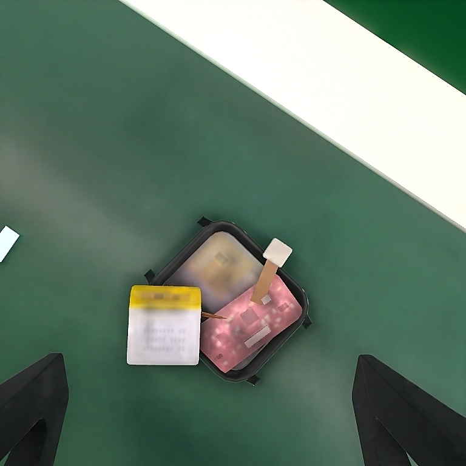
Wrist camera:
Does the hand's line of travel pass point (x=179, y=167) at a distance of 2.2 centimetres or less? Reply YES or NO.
NO

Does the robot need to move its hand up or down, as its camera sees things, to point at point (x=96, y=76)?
up

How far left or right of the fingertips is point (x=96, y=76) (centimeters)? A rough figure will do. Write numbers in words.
four centimetres to the left

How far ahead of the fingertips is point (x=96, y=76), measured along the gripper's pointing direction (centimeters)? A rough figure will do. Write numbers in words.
eight centimetres

